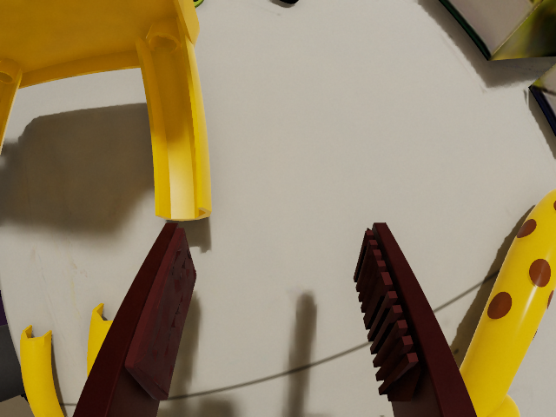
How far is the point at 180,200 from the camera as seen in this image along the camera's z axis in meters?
0.12

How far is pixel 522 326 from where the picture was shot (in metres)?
0.09

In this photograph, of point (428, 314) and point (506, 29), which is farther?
point (506, 29)

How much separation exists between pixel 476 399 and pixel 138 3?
24.4cm

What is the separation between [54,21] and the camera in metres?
0.08

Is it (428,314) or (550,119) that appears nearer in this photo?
(428,314)

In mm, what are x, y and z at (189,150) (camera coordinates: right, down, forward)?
(-40, -27, 122)

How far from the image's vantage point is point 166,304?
60 mm

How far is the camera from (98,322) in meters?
0.12

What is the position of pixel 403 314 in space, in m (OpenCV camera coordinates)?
(0.027, 0.023, 0.052)

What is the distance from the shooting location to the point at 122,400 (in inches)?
1.46

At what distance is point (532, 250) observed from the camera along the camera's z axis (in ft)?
0.35

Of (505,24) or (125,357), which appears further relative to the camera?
(505,24)

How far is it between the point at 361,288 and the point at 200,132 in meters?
0.08

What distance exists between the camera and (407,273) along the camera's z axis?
0.197 ft

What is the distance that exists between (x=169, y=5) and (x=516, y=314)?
0.722ft

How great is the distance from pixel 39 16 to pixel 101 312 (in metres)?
0.17

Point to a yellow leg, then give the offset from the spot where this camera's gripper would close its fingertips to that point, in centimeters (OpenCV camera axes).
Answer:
(184, 147), offset (-4.2, -4.2, 3.9)
